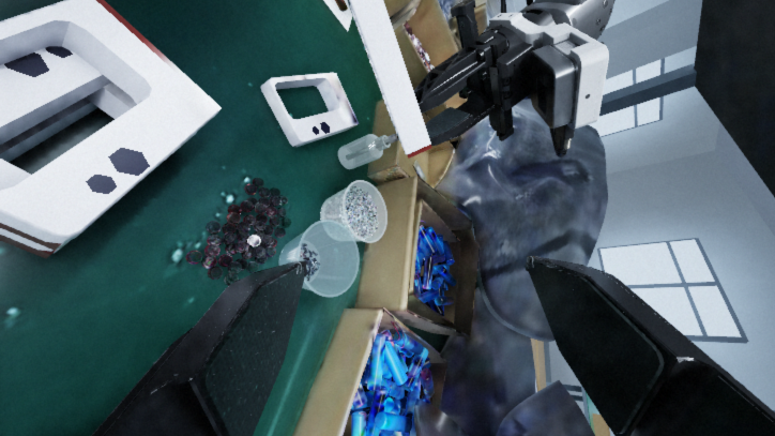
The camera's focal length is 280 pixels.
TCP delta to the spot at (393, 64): 0.3 inches left, 2.8 inches up and 4.0 inches forward
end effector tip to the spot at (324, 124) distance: 10.6 inches
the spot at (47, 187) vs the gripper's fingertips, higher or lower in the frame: higher
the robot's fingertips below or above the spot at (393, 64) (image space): below
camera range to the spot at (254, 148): 10.3 inches
